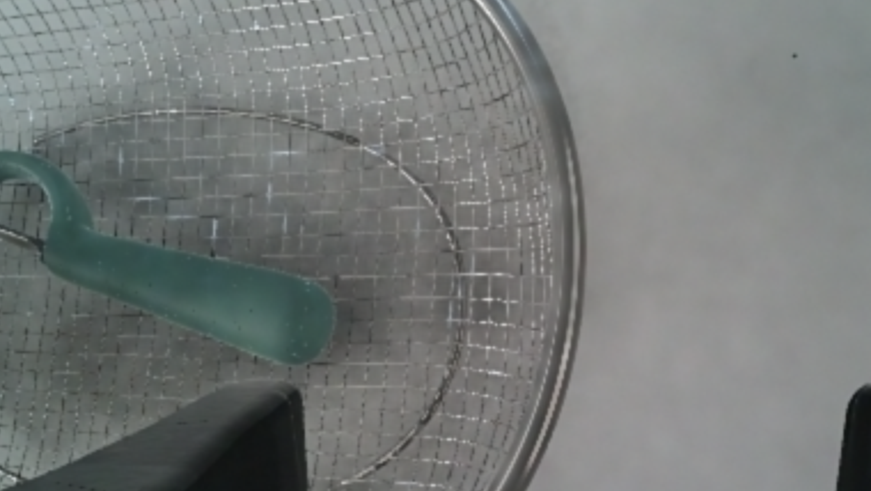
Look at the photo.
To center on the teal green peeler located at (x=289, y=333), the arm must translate left.
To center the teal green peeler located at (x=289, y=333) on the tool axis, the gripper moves 5.8 cm to the left and 3.3 cm down.
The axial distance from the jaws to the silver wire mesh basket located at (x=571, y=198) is 8.8 cm.
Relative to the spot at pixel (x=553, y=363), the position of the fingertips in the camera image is lower.
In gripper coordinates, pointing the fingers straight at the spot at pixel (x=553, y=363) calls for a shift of 0.5 cm to the right and 1.7 cm down.
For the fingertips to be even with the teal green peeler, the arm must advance 13.8 cm.
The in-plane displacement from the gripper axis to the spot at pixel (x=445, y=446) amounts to 1.8 cm to the left and 6.7 cm down.
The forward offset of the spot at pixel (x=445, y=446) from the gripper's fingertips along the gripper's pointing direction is 14.2 cm.
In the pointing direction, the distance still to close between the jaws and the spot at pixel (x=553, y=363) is 7.5 cm.
